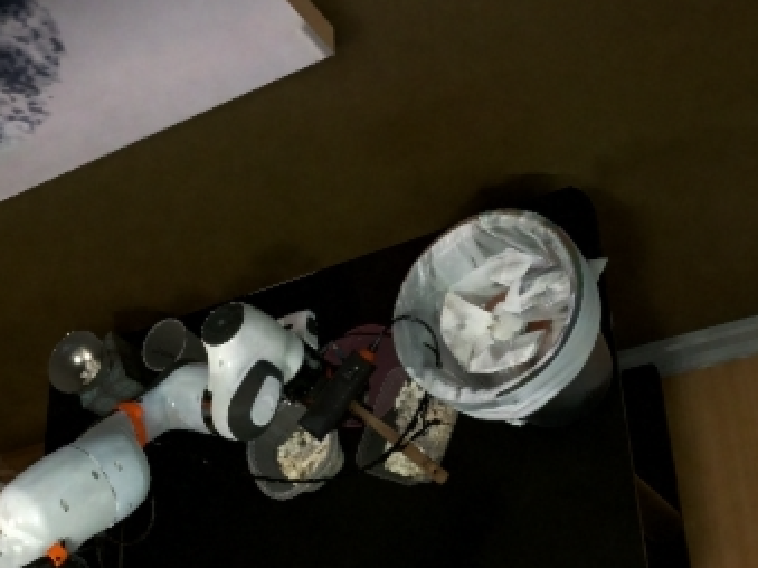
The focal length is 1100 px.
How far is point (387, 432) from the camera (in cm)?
170.2
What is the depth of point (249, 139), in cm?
167.8
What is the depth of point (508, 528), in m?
1.677
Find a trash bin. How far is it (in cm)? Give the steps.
Location: (582, 383)
Opposite edges: (503, 210), (503, 420)
Apparent size = 420 - 210 = 210 px
True size ≈ 29.4 cm
Distance = focal length * true size / apparent size = 1100 * 29.4 / 210 = 154.0 cm
